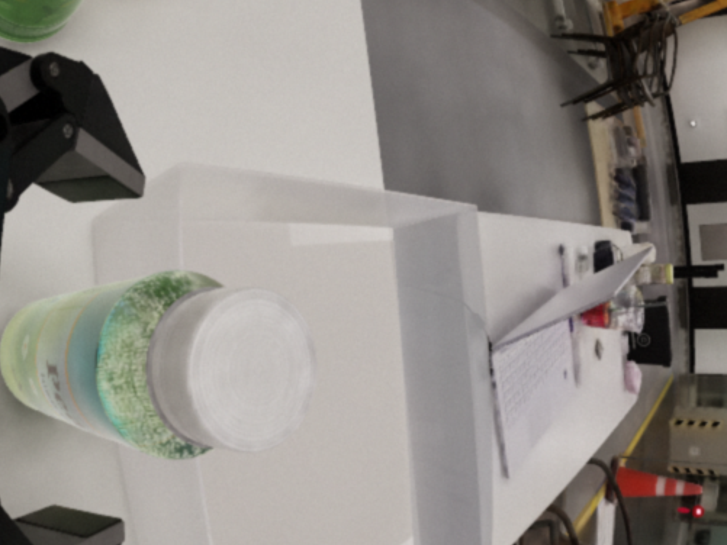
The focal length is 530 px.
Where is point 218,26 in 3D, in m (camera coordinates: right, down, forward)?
(-0.100, -0.175, 0.338)

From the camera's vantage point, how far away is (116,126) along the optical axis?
0.128m

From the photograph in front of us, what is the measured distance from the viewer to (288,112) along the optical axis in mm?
384

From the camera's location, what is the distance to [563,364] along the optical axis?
1.033 m

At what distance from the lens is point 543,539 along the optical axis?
5.497ft

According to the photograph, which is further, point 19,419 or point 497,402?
point 497,402

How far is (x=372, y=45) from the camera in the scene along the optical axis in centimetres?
177.4

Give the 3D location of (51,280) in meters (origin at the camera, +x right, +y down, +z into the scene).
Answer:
(-0.161, 0.000, 0.243)

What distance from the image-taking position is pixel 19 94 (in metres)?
0.093

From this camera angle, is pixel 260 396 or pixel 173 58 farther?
pixel 173 58

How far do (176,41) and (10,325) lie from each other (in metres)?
0.206

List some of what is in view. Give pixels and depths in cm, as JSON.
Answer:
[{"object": "laptop", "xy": [533, 393], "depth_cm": 90.1}]

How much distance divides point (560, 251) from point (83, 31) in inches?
38.75

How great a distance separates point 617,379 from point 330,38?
1381 mm

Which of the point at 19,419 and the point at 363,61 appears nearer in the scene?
the point at 19,419

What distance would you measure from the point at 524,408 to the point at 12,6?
0.888m

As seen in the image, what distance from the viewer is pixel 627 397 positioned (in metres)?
1.549

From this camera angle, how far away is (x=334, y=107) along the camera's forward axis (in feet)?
1.389
